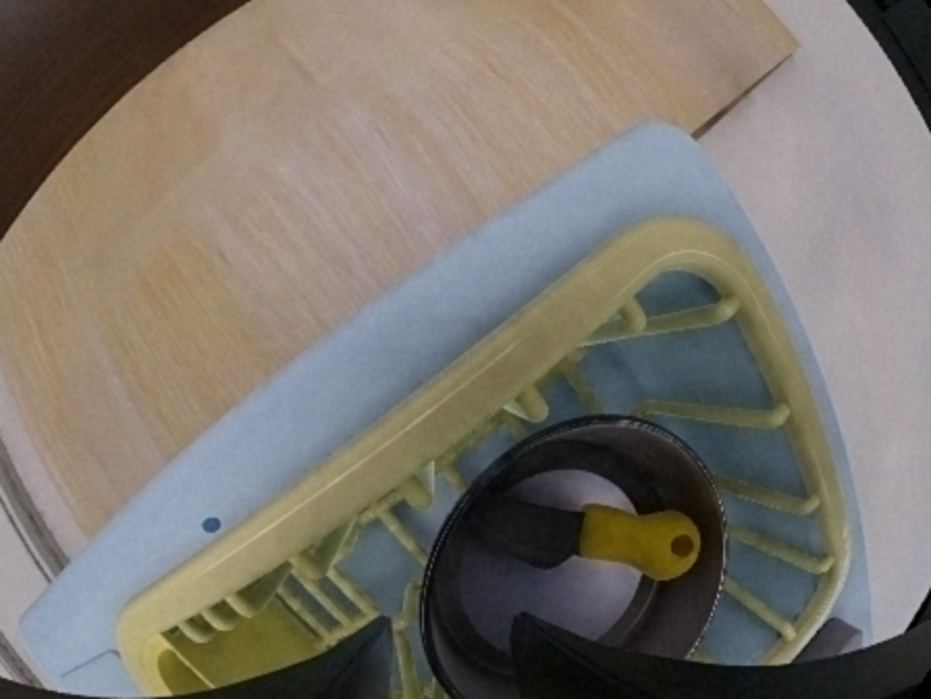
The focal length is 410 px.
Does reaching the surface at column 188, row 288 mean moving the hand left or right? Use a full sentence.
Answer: With respect to the fingers, the surface at column 188, row 288 is located on the left.
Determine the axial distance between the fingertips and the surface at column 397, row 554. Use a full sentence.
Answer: Only counting the approach direction, the surface at column 397, row 554 is forward of the fingertip plane by 5.0 centimeters.
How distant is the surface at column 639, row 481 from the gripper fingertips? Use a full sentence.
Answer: From the fingertips, the distance to the surface at column 639, row 481 comes to 8.4 centimeters.
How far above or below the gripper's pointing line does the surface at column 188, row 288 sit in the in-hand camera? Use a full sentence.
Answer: From the hand camera's perspective, the surface at column 188, row 288 is offset from the gripper centerline by 6.7 centimeters up.
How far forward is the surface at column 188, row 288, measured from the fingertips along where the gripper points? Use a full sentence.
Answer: For the fingertips to be even with the surface at column 188, row 288, the arm must advance 9.9 centimeters.
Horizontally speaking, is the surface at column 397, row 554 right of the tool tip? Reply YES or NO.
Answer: NO
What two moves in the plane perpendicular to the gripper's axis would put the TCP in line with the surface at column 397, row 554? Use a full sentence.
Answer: The sideways and vertical offset from the gripper's axis to the surface at column 397, row 554 is 1.7 centimeters left and 2.4 centimeters down.
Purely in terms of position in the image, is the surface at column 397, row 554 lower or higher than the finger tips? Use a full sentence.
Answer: In the image, the surface at column 397, row 554 appears higher than the finger tips.
